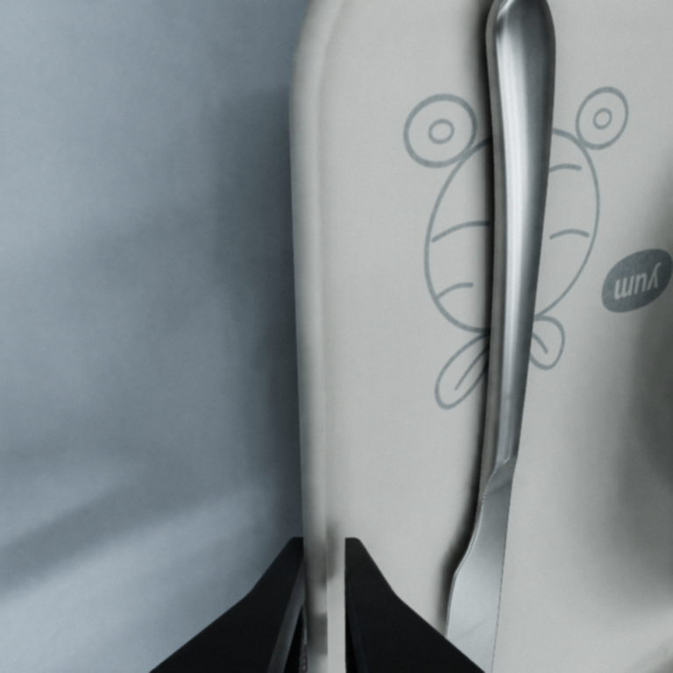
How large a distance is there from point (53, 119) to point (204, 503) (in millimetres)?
102

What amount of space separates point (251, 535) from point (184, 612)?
0.027 metres

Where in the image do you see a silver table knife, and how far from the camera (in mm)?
(511, 80), 136 mm

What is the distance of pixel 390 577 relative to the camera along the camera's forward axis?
17.4 centimetres

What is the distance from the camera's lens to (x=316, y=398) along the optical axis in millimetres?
127

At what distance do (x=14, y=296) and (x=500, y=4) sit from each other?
0.367ft

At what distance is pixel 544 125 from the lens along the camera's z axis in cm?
14.5

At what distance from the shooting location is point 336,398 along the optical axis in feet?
0.479

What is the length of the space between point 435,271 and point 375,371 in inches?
0.98

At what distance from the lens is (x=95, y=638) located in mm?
181

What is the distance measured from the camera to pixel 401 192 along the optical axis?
0.140 m

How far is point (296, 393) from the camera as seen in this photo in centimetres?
19.3

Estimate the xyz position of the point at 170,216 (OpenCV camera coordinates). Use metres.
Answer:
(-0.038, -0.027, 0.159)

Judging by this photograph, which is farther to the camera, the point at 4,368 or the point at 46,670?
the point at 46,670

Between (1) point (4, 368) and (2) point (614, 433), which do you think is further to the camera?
(2) point (614, 433)

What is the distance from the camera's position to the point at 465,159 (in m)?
0.147

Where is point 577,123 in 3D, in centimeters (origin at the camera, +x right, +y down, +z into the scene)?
(5.6, -4.9, 16.2)

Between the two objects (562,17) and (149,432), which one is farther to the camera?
(149,432)
